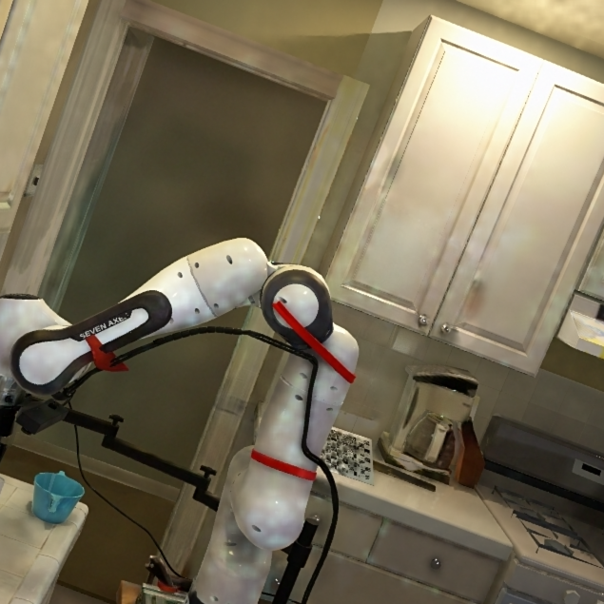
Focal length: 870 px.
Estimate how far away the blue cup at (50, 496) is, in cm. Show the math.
Physical size ≈ 10.1 cm
Endpoints: (37, 517), (65, 475)
Size in pixels = √((65 − 37)² + (517 − 475)²) = 50 px
Depth = focal length × physical size / size in pixels = 870 × 10.1 / 50 = 175.7 cm
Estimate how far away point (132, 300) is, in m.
1.322
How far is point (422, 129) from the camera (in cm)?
270.1
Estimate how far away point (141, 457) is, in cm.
186.3
